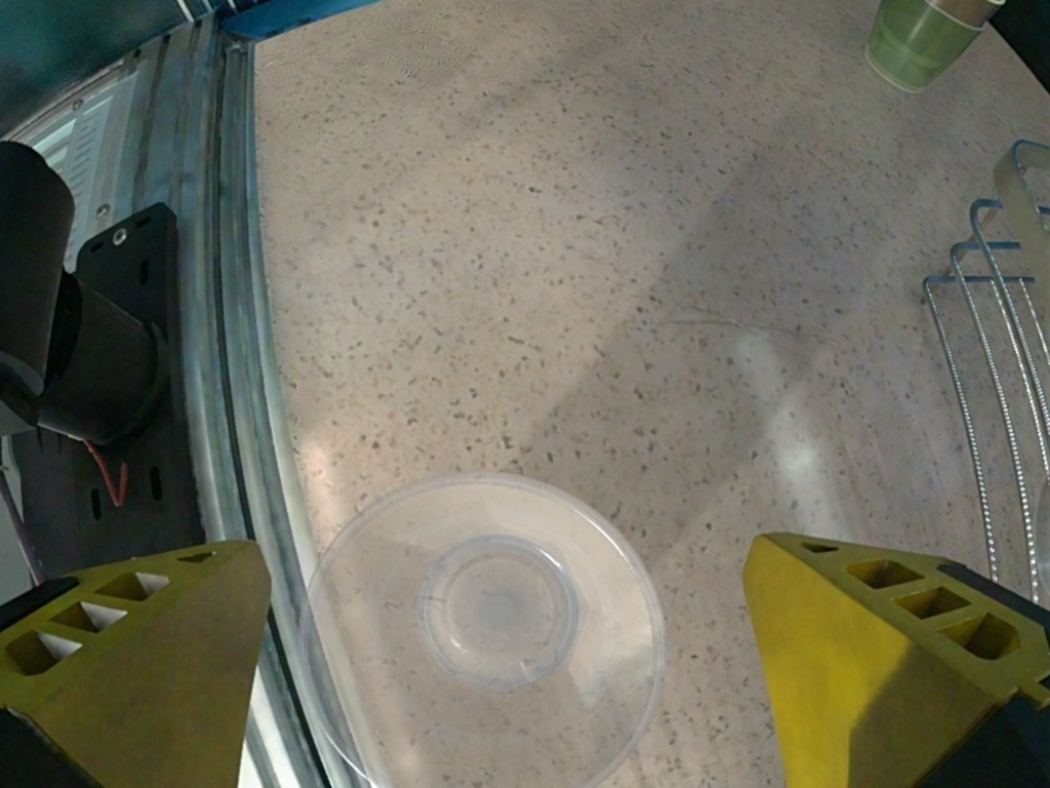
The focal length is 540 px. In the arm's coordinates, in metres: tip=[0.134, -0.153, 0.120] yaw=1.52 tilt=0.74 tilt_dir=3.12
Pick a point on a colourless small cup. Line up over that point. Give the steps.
Colourless small cup: pixel (441, 609)
Going straight down, the gripper lands at: (516, 558)
Gap right in the picture ≈ -0.028 m
Gap up in the picture ≈ -0.019 m
Picture right, in the arm's axes = (cos(yaw), sin(yaw)) = (cos(1.52), sin(1.52)) = (0.051, 0.999)
Picture up, in the arm's axes = (-sin(yaw), cos(yaw)) = (-0.999, 0.051)
Move = gap right · picture right + gap up · picture up = -0.028 · (0.051, 0.999) + (-0.019) · (-0.999, 0.051) = (0.018, -0.029) m
New position = tip + move = (0.134, -0.153) + (0.018, -0.029) = (0.152, -0.182) m
Distance to move = √(0.018² + (-0.029)²) = 0.034 m
Already lined up (within 0.02 m)? 0.034 ≥ 0.02, so no
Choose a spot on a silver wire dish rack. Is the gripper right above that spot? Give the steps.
Silver wire dish rack: pixel (1026, 217)
Going straight down, the gripper lands at: (516, 558)
Gap right in the picture ≈ 0.177 m
Gap up in the picture ≈ 0.092 m
Picture right, in the arm's axes = (cos(yaw), sin(yaw)) = (cos(1.52), sin(1.52)) = (0.051, 0.999)
Picture up, in the arm's axes = (-sin(yaw), cos(yaw)) = (-0.999, 0.051)
Move = gap right · picture right + gap up · picture up = 0.177 · (0.051, 0.999) + 0.092 · (-0.999, 0.051) = (-0.083, 0.182) m
New position = tip + move = (0.134, -0.153) + (-0.083, 0.182) = (0.051, 0.029) m
Distance to move = √((-0.083)² + 0.182²) = 0.200 m
Lined up (within 0.02 m)? 0.200 ≥ 0.02, so no
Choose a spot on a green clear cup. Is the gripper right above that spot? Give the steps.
Green clear cup: pixel (911, 26)
Going straight down, the gripper lands at: (516, 558)
Gap right in the picture ≈ 0.257 m
Gap up in the picture ≈ 0.286 m
Picture right, in the arm's axes = (cos(yaw), sin(yaw)) = (cos(1.52), sin(1.52)) = (0.051, 0.999)
Picture up, in the arm's axes = (-sin(yaw), cos(yaw)) = (-0.999, 0.051)
Move = gap right · picture right + gap up · picture up = 0.257 · (0.051, 0.999) + 0.286 · (-0.999, 0.051) = (-0.273, 0.271) m
New position = tip + move = (0.134, -0.153) + (-0.273, 0.271) = (-0.139, 0.118) m
Distance to move = √((-0.273)² + 0.271²) = 0.385 m
Lined up (within 0.02 m)? 0.385 ≥ 0.02, so no
